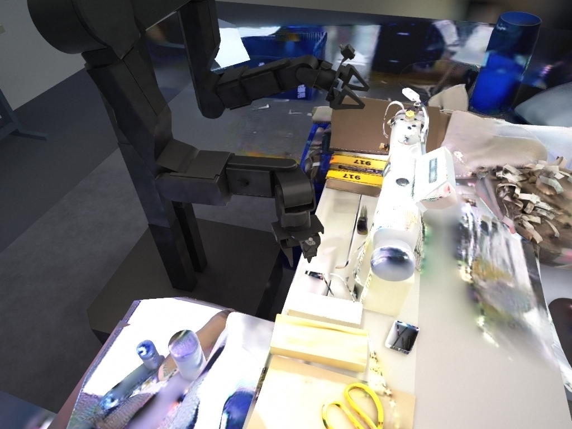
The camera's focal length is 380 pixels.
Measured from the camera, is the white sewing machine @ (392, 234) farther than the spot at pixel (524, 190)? No
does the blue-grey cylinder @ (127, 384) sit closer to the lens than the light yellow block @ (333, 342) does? No
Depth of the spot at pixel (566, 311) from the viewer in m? 0.930m
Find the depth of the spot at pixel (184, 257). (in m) 1.331m
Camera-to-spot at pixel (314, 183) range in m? 1.696m
